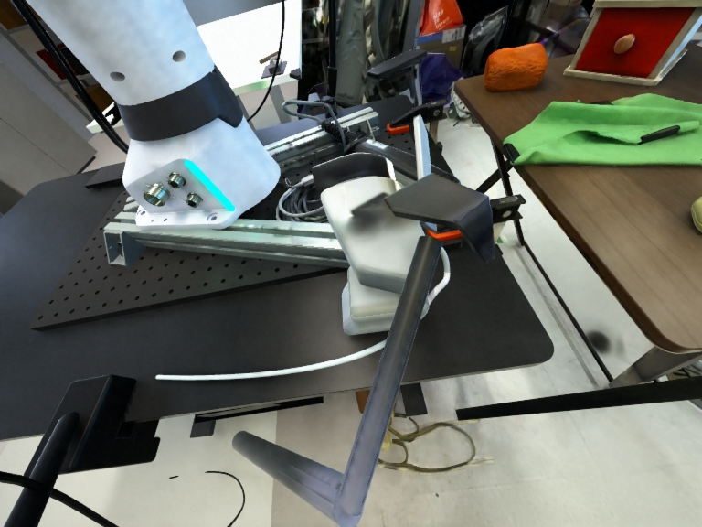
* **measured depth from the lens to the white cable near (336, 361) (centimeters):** 20.1
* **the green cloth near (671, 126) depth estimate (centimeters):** 33.9
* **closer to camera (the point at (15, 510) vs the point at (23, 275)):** point at (15, 510)
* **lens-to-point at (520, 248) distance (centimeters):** 108.8
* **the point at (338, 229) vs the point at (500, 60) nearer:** point at (338, 229)
